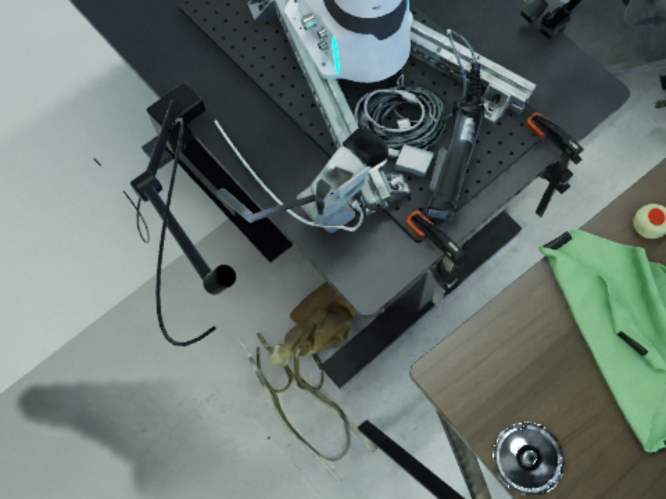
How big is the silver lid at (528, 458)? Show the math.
True span ≈ 10.0 cm
Edge pixels: (502, 432), (556, 486)
Apparent span = √((556 - 502)² + (486 - 432)²) = 76 px
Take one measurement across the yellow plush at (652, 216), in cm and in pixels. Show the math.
True span ≈ 5.2 cm
Edge pixels: (652, 204), (652, 238)
Apparent span = 238 - 204 = 34 px
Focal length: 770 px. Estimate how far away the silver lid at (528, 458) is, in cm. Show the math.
Distance from the camera = focal length × true span / apparent span = 770 × 10.0 / 76 = 101.3 cm
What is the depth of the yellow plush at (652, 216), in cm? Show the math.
Distance from the camera = focal length × true span / apparent span = 770 × 5.2 / 34 = 117.8 cm
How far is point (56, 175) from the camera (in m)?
2.014
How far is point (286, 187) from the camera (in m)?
1.220
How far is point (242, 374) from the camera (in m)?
1.821
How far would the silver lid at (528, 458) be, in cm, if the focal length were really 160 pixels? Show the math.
Distance from the camera = focal length × true span / apparent span = 160 × 10.0 / 76 = 21.1 cm
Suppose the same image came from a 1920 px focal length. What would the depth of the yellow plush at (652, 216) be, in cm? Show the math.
Distance from the camera = focal length × true span / apparent span = 1920 × 5.2 / 34 = 293.6 cm
